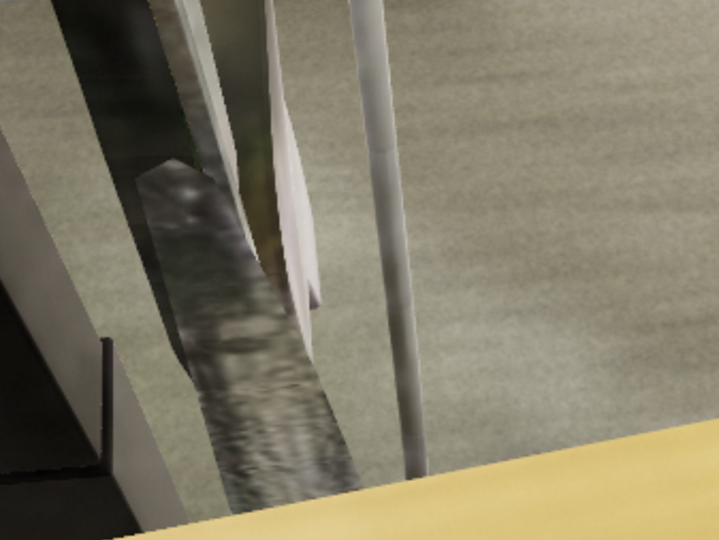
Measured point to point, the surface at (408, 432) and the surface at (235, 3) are 0.08 m apart.
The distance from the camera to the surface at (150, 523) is 0.62 m.
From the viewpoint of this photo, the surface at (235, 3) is 0.27 m away.
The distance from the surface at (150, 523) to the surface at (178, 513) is 0.08 m.
